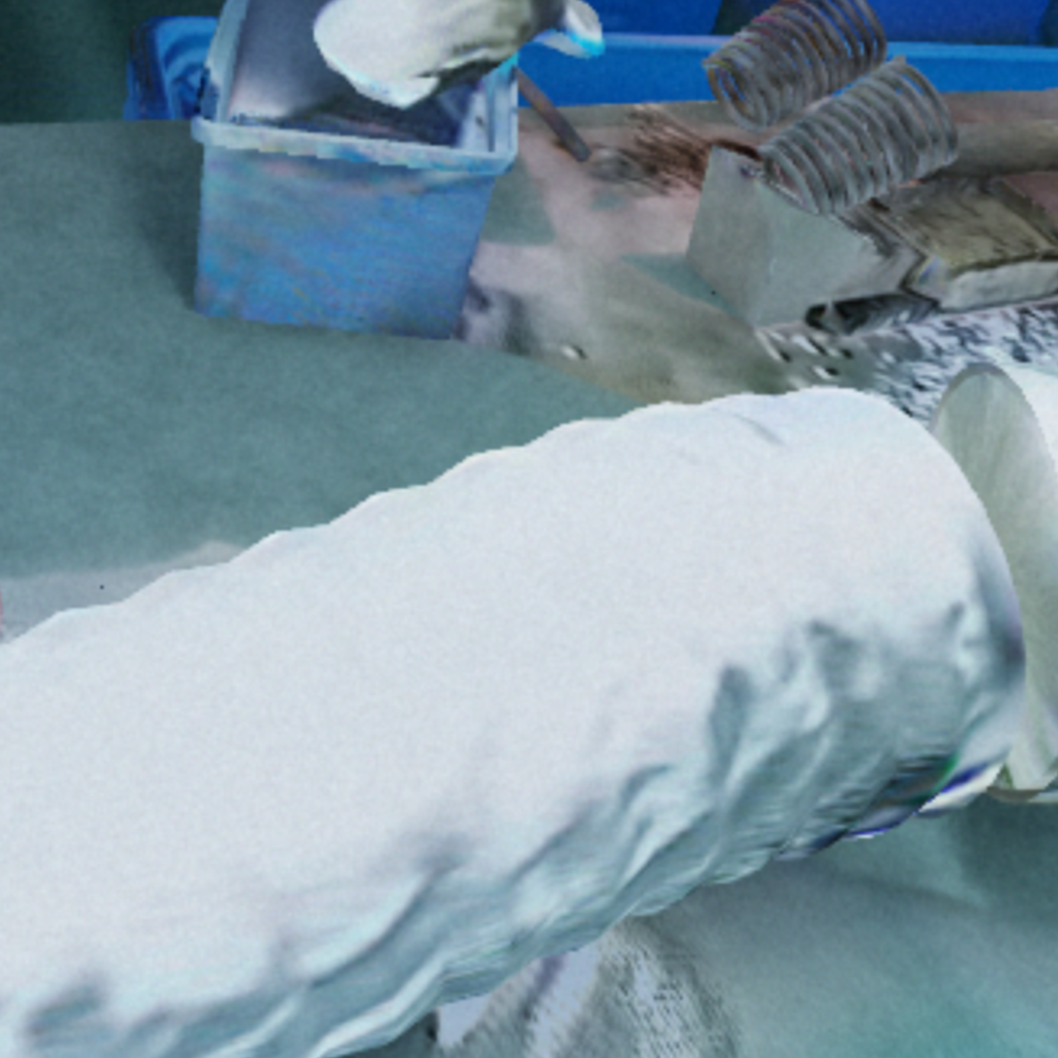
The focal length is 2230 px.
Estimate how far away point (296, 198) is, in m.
0.70
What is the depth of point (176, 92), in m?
1.33
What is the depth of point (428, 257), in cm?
71.0
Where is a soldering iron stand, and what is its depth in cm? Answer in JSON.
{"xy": [965, 231], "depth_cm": 78.8}
